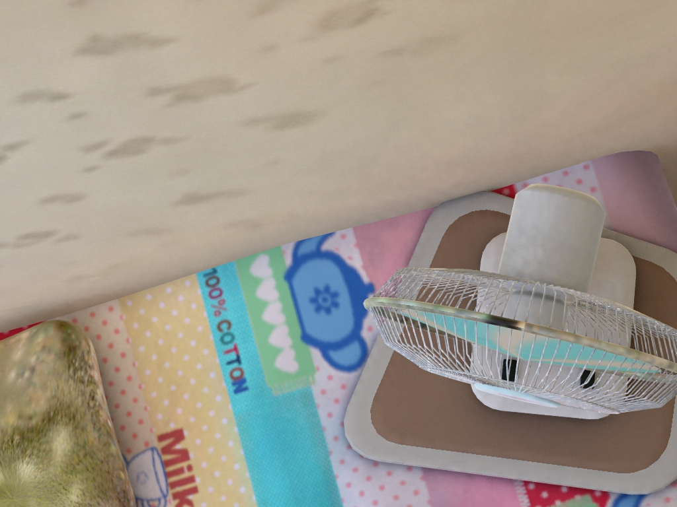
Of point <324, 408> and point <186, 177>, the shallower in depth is point <186, 177>.
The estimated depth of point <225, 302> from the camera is 2.21 metres.
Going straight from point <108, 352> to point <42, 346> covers 0.10 metres.
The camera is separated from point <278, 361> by 2.18 metres.
